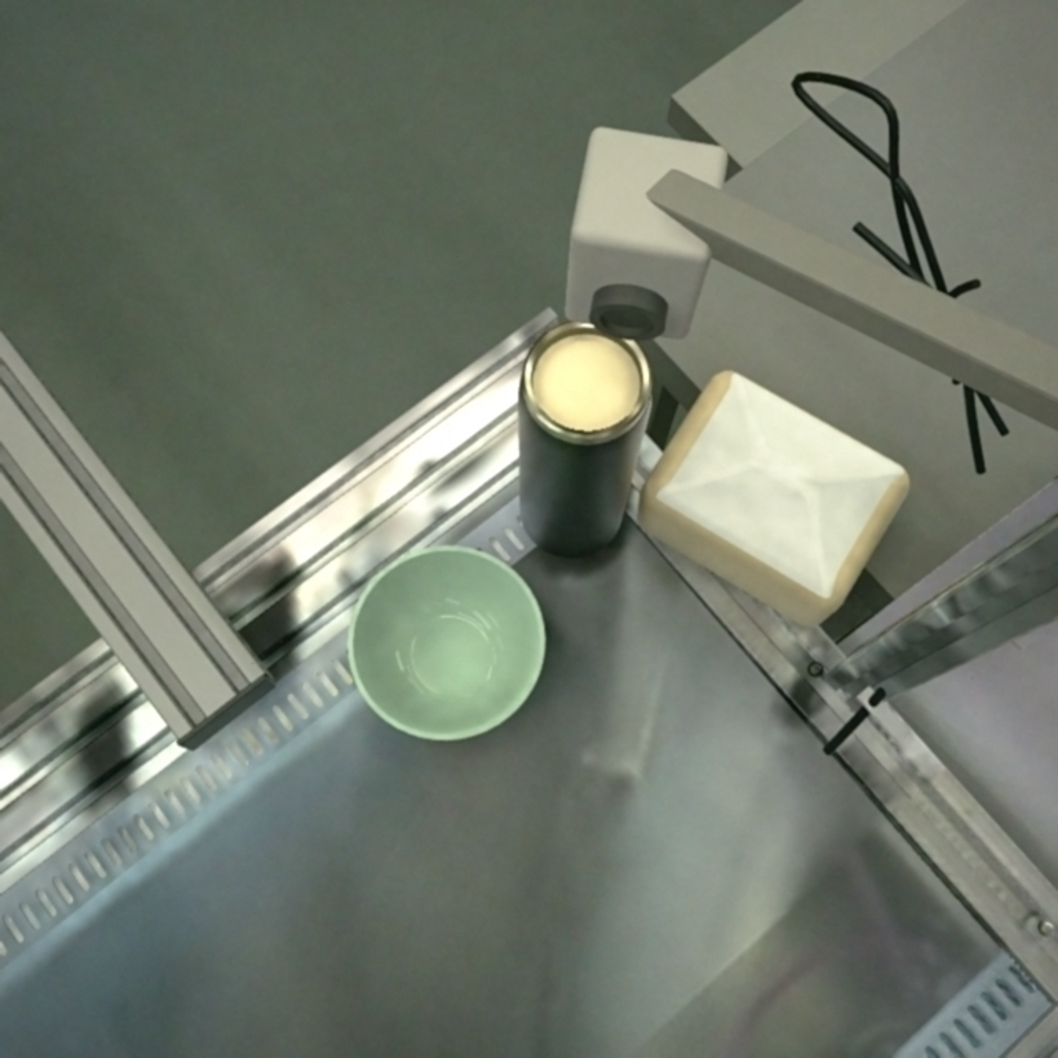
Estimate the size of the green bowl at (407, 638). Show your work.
Physical size ≈ 11.0 cm
Edge pixels: (347, 642), (545, 642)
Apparent size = 545 - 347 = 198 px
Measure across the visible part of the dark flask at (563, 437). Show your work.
Physical size ≈ 6.2 cm
Edge pixels: (518, 426), (637, 456)
Apparent size = √((637 - 518)² + (456 - 426)²) = 123 px
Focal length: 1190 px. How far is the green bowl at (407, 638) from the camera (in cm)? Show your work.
Distance from the camera = focal length × physical size / apparent size = 1190 × 11.0 / 198 = 66.1 cm
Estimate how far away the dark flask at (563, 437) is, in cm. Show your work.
Distance from the camera = focal length × physical size / apparent size = 1190 × 6.2 / 123 = 60.0 cm
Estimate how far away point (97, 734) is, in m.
0.713
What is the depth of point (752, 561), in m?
0.658
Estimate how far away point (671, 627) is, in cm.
72.2
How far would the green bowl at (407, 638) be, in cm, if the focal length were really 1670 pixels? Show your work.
Distance from the camera = focal length × physical size / apparent size = 1670 × 11.0 / 198 = 92.8 cm
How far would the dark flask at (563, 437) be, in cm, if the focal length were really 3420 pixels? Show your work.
Distance from the camera = focal length × physical size / apparent size = 3420 × 6.2 / 123 = 172.4 cm
